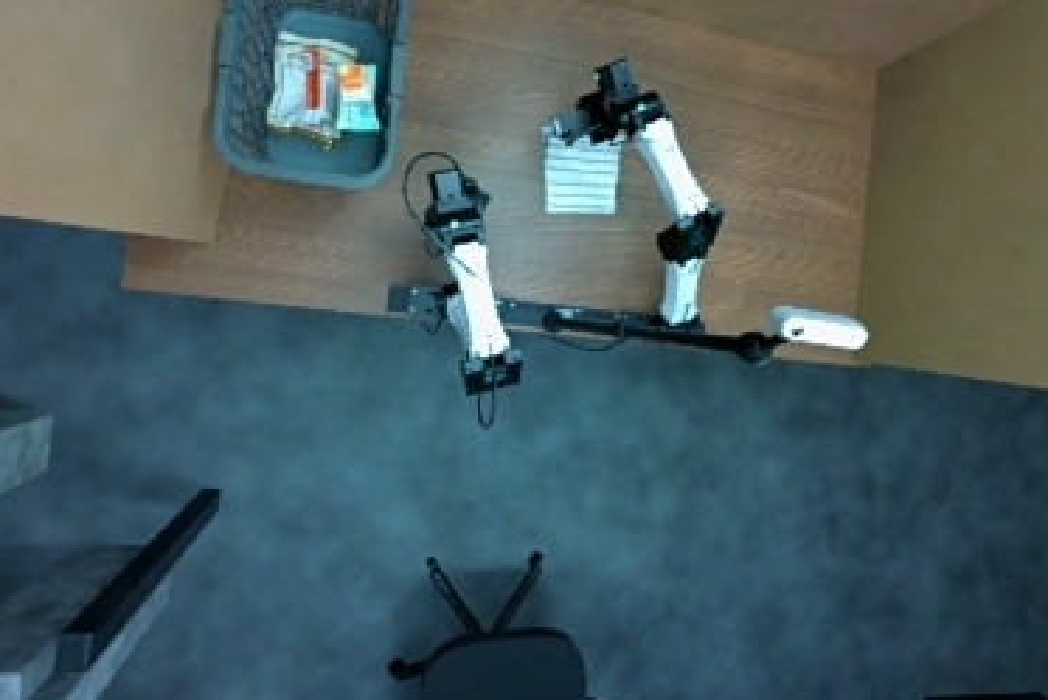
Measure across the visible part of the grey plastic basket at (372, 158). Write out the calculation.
True span ≈ 30.2 cm
Edge pixels: (219, 43), (404, 62)
Apparent span = √((404 − 219)² + (62 − 43)²) = 186 px
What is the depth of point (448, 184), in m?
1.006
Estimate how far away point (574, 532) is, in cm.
223.4
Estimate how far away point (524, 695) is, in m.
1.707
